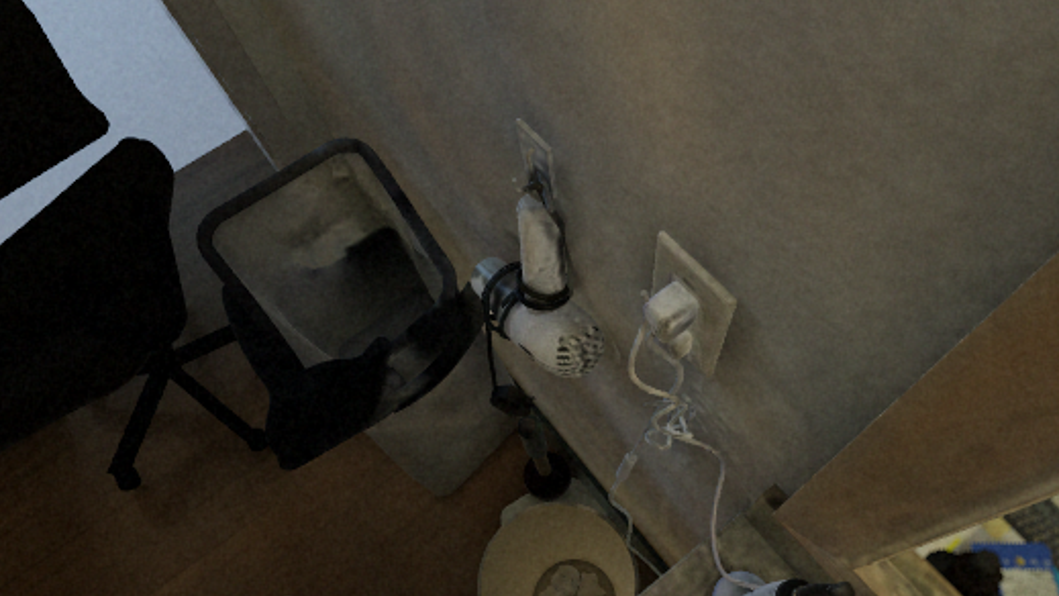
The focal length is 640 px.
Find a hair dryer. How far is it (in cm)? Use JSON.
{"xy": [541, 294], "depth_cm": 62.2}
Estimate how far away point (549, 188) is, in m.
0.518
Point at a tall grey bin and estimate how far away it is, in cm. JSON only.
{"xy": [333, 256], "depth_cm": 118.6}
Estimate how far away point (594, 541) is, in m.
1.259
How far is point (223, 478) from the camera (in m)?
1.622
